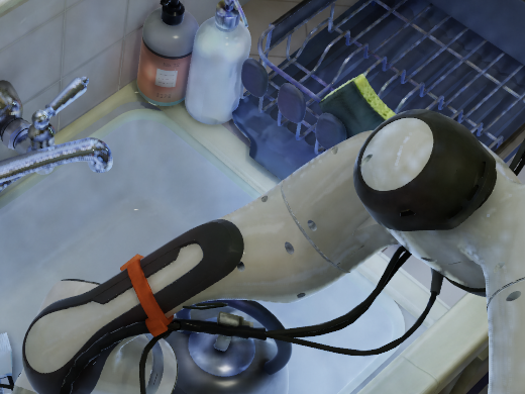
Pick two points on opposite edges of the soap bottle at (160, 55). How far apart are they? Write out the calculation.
True size ≈ 6.5 cm
Edges: (140, 51), (190, 61)
Size in the image = sqrt((190 - 140)^2 + (61 - 51)^2) = 51 px
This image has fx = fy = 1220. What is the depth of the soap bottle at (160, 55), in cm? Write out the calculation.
Depth = focal length * true size / size in the image = 1220 * 6.5 / 51 = 155.5 cm
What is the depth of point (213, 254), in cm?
112.6
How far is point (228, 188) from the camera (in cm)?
158.7
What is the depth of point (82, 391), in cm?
118.2
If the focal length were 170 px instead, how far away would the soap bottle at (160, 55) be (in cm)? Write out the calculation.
Depth = focal length * true size / size in the image = 170 * 6.5 / 51 = 21.7 cm
